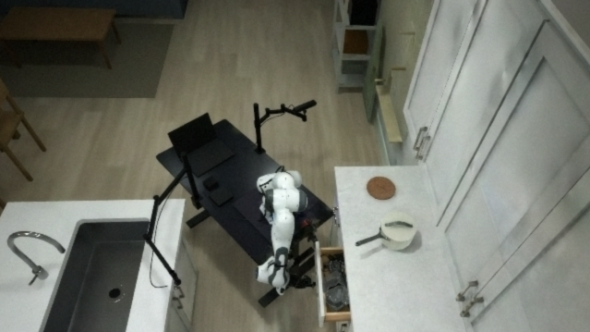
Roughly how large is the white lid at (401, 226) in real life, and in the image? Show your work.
Actual size ≈ 20.2 cm
Edges: (380, 226), (416, 226)
Size in pixels = 416 - 380 = 36 px
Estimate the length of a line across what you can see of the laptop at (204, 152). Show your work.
Actual size ≈ 35.3 cm
Edges: (187, 123), (214, 168)
Size in pixels = sqrt((214 - 187)^2 + (168 - 123)^2) = 52 px
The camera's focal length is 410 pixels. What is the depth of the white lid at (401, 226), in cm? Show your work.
Depth = focal length * actual size / size in pixels = 410 * 20.2 / 36 = 230.1 cm
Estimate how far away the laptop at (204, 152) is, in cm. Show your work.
Depth = focal length * actual size / size in pixels = 410 * 35.3 / 52 = 278.3 cm
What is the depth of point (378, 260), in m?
2.267
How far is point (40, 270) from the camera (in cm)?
202.6
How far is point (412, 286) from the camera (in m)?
2.185
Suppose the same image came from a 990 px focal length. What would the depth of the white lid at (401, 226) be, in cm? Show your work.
Depth = focal length * actual size / size in pixels = 990 * 20.2 / 36 = 555.5 cm
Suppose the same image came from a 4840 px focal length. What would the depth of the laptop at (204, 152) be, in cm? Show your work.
Depth = focal length * actual size / size in pixels = 4840 * 35.3 / 52 = 3285.6 cm
